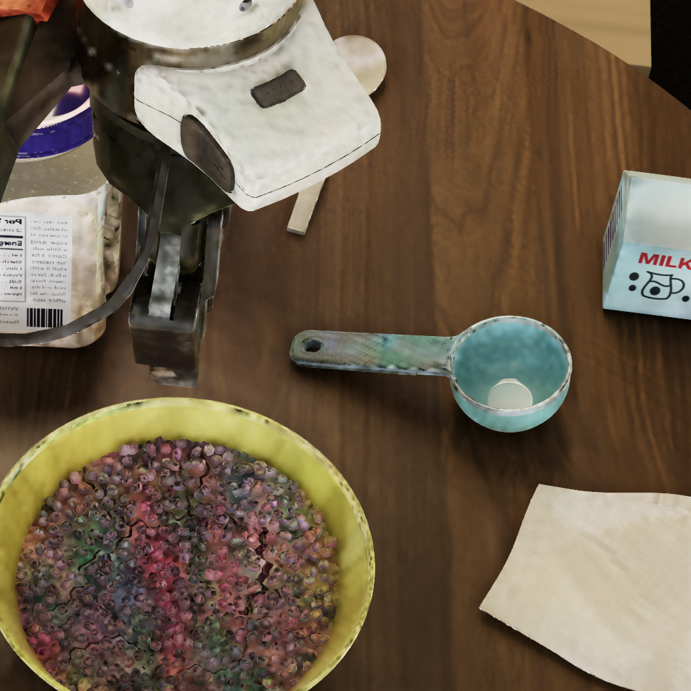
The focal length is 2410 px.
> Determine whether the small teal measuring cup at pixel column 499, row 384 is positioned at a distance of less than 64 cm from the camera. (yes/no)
No
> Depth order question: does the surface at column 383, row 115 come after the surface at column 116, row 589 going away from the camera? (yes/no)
Yes
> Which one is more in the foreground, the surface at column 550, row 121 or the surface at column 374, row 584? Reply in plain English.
Of the two, the surface at column 550, row 121 and the surface at column 374, row 584, the one nearest the camera is the surface at column 374, row 584.
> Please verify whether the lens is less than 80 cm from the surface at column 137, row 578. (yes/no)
No
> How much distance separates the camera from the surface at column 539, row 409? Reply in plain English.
Seen from the camera, the surface at column 539, row 409 lies at a depth of 119 cm.
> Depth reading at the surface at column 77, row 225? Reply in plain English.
Along the camera's viewing axis, the surface at column 77, row 225 is 114 cm out.
